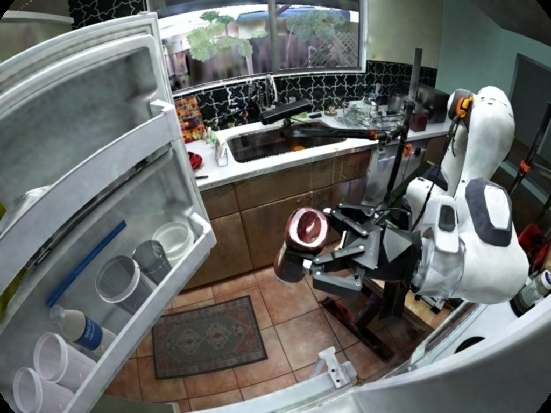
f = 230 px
The camera sees the water bottle at (87, 331) at a depth of 236 millimeters.
The picture puts the red sauce bottle at (310, 224) at a depth of 308 millimeters.
Seen from the camera, the tall clear tub at (114, 274) lies at a depth of 340 millimeters.
In camera coordinates, pixel (448, 210) has a depth of 215 millimeters.
Pixel (225, 231) appears at a camera distance of 1342 millimeters.
Checking pixel (466, 214) against pixel (330, 84), the farther from the camera turns out to be pixel (330, 84).
In terms of distance to the camera, between pixel (501, 215) and the jar at (520, 293) the larger belongs to the jar at (520, 293).
The depth of pixel (141, 38) is 231 millimeters.
